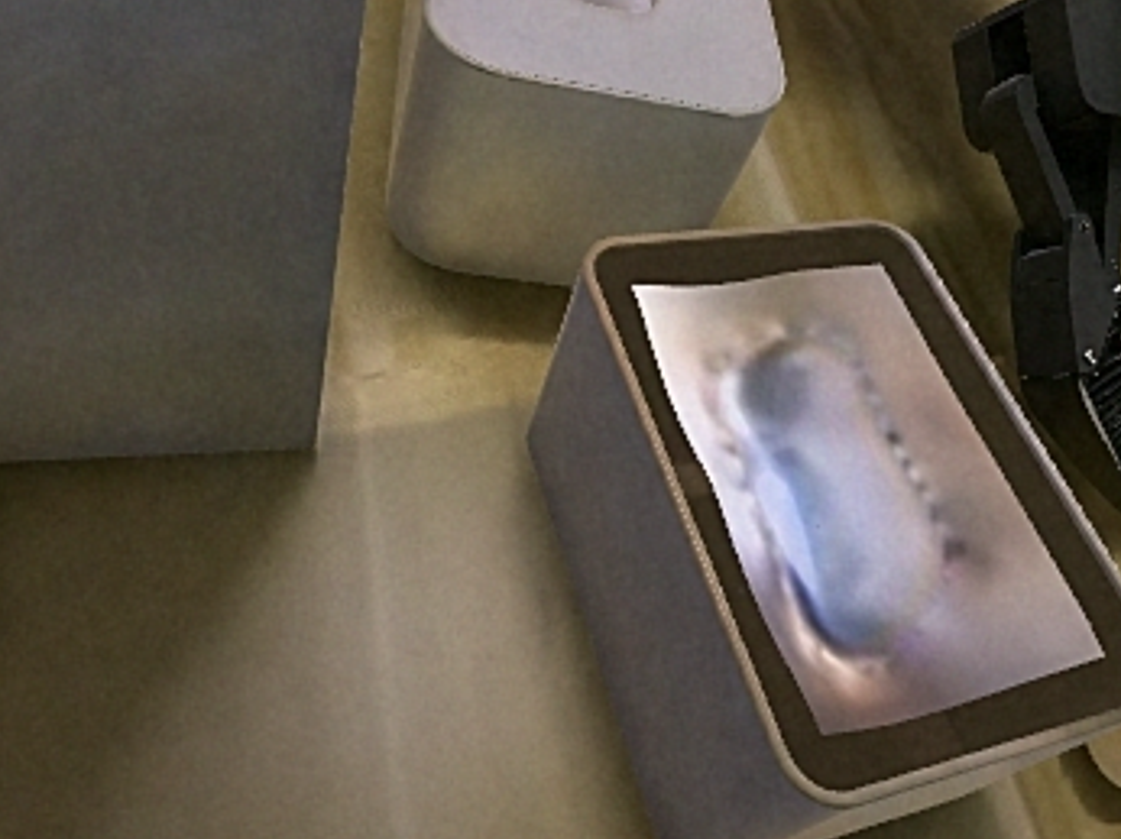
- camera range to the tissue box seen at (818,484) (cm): 26.8
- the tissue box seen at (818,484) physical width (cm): 12.5
